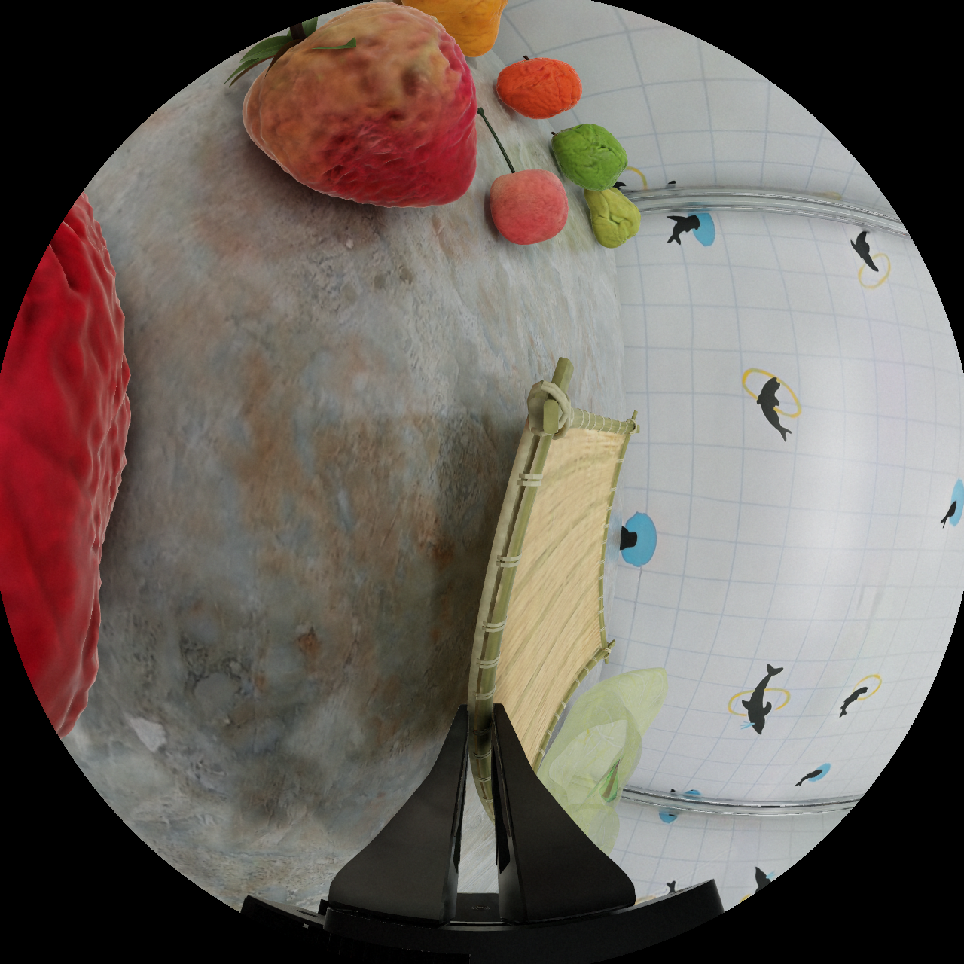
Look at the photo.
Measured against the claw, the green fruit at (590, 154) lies right.
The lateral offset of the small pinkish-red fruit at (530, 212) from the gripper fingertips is 0.9 inches to the right.
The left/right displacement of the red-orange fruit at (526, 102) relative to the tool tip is 1.2 inches to the right.
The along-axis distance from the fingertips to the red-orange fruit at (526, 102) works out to 5.4 inches.
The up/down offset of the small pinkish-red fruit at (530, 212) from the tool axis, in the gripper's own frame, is 7.4 inches up.
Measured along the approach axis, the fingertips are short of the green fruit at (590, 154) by 8.0 inches.
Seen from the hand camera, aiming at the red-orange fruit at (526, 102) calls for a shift up.
